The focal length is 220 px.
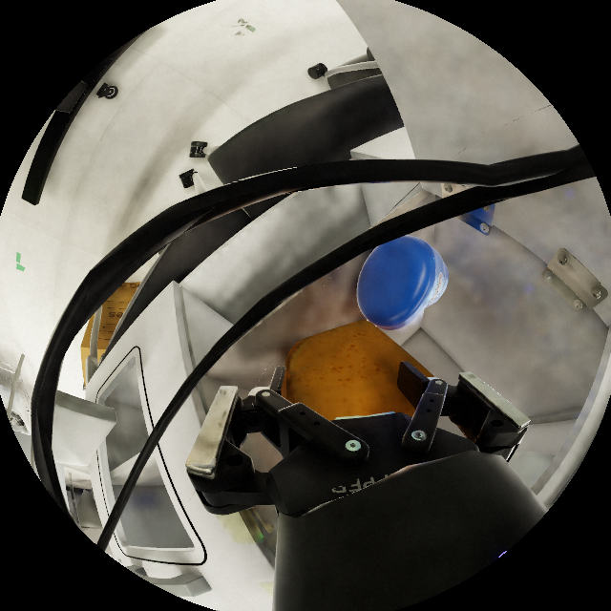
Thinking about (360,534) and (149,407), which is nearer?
(360,534)

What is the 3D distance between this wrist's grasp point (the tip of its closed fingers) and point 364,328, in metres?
0.050

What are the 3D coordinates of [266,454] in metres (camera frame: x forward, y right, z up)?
(0.133, -0.028, -0.110)

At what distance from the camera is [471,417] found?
8.7 centimetres

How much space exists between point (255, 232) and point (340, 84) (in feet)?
2.240

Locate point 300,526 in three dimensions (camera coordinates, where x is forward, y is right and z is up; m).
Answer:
(0.031, -0.001, -0.049)

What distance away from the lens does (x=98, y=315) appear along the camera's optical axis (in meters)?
0.384

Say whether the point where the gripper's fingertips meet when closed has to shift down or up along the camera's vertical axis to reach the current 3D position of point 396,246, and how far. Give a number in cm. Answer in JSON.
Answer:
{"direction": "up", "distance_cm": 8.7}

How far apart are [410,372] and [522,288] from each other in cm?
12.0

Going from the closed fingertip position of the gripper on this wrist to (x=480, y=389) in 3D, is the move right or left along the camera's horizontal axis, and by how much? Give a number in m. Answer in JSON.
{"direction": "right", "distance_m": 0.064}

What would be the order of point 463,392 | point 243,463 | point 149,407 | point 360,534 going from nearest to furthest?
1. point 360,534
2. point 243,463
3. point 463,392
4. point 149,407

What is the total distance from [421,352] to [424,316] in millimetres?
68

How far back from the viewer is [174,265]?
0.239 meters

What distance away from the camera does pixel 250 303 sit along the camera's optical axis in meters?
0.271

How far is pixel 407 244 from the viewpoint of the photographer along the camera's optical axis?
0.122 meters

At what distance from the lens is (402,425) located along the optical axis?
0.079 metres

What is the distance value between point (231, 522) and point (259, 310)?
0.115 metres

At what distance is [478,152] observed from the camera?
0.236 ft

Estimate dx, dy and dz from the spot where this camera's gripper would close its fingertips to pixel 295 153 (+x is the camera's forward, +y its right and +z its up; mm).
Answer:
(52, -41, 232)

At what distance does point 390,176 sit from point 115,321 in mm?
696

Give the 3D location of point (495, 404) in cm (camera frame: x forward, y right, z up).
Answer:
(6.9, 9.0, -4.7)

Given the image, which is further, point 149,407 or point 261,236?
point 261,236

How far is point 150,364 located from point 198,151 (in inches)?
22.44

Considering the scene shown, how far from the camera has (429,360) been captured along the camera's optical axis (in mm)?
331

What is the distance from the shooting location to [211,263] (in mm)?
209

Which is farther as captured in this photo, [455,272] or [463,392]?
[455,272]

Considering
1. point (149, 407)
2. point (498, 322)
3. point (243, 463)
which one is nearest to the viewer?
point (243, 463)
